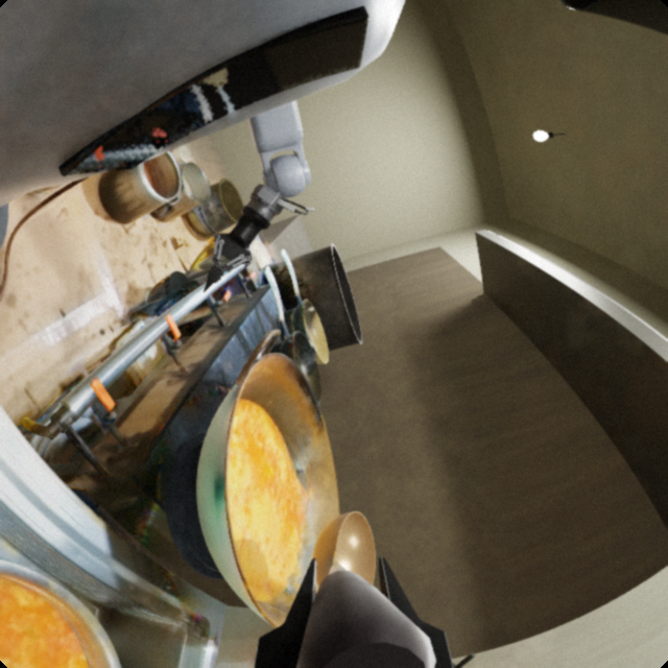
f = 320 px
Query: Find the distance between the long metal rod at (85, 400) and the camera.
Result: I'd estimate 373 mm.
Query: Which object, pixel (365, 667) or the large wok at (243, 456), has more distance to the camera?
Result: The farther one is the large wok at (243, 456).
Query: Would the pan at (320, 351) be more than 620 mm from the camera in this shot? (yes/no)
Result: Yes
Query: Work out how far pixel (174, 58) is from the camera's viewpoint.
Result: Its depth is about 63 mm.
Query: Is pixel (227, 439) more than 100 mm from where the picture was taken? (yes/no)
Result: Yes
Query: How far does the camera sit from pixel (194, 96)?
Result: Estimated at 93 mm.
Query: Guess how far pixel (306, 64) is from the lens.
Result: Looks like 100 mm.
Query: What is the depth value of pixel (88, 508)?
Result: Somewhere near 280 mm.
